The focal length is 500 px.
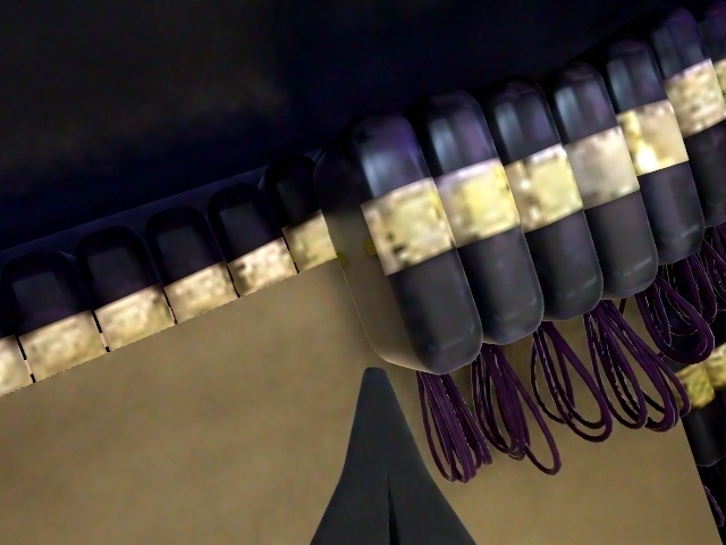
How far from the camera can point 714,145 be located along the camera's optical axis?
0.192 metres

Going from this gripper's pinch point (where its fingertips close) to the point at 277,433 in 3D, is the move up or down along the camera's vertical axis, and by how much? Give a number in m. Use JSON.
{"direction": "down", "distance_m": 0.036}

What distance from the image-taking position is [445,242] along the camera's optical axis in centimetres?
15.6

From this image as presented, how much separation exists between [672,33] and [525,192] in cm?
8.8

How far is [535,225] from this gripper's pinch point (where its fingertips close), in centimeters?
8.1

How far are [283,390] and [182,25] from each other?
0.141m

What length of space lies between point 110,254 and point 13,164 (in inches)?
2.68

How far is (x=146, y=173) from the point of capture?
0.561ft

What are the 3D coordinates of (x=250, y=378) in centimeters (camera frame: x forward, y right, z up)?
(19.5, -4.4, -4.1)

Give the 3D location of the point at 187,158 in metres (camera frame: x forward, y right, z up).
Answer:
(0.173, -0.061, 0.040)

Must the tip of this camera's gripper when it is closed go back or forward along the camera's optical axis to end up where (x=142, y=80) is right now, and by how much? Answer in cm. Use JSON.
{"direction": "back", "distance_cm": 2.0}

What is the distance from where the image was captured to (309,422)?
0.201m

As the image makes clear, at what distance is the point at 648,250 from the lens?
0.594 ft

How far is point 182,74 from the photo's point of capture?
0.110 metres

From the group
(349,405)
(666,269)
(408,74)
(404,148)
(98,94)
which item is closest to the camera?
(98,94)

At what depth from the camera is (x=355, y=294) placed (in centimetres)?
19.6

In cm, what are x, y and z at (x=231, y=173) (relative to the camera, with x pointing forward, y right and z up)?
(21.9, -5.8, 4.4)

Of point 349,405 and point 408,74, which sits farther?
point 349,405

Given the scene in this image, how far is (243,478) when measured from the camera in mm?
192

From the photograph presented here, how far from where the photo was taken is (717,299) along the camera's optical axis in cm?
24.7

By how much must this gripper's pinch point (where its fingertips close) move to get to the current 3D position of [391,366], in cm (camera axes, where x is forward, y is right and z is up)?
(8.8, 0.9, -1.3)

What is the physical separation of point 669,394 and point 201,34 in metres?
0.198

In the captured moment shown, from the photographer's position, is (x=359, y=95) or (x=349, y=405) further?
(x=349, y=405)

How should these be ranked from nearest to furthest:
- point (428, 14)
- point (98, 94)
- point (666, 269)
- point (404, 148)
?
1. point (98, 94)
2. point (428, 14)
3. point (404, 148)
4. point (666, 269)

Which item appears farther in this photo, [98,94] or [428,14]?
[428,14]

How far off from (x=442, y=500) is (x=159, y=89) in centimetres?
10.4
